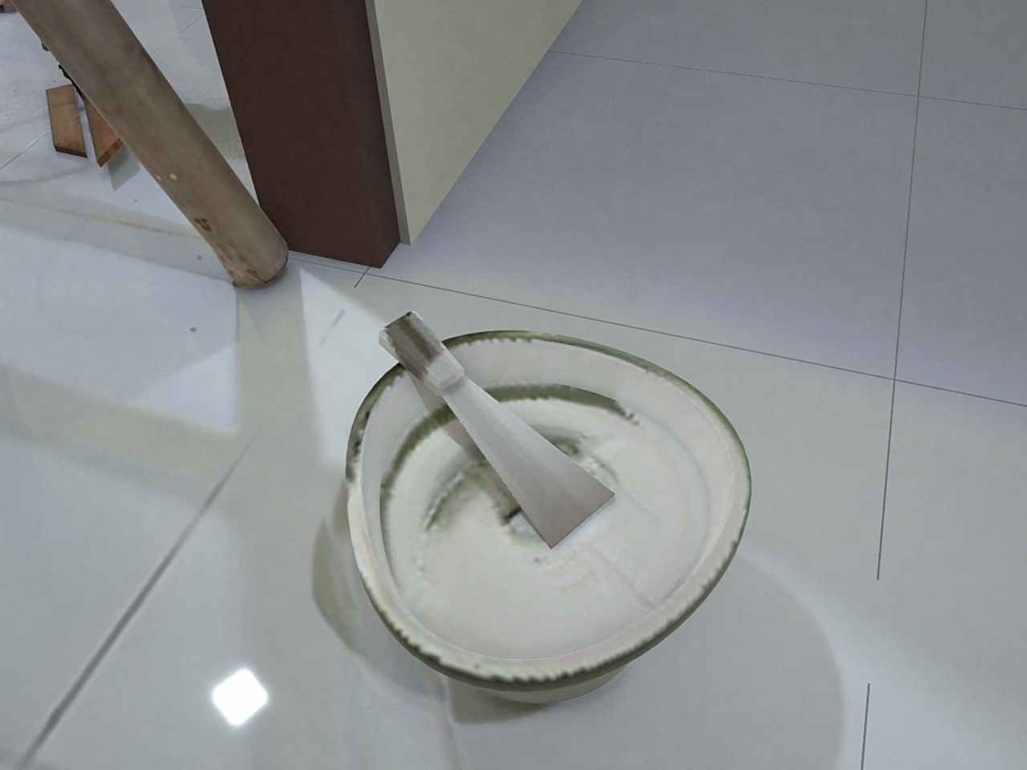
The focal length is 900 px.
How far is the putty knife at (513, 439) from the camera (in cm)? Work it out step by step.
Real span ~ 17.9 cm
Edge pixels: (406, 313), (583, 522)
Apparent span = sqrt((583 - 406)**2 + (522 - 313)**2) = 274 px
Distance from the camera = focal length * real span / apparent span = 900 * 17.9 / 274 = 58.8 cm
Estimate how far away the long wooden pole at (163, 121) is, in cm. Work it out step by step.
Real span ~ 5.8 cm
Edge pixels: (129, 149), (185, 105)
Apparent span = sqrt((185 - 129)**2 + (149 - 105)**2) = 71 px
Distance from the camera = focal length * real span / apparent span = 900 * 5.8 / 71 = 73.5 cm
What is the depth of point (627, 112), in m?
1.09
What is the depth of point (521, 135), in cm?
106.1
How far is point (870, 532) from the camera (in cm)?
65.8
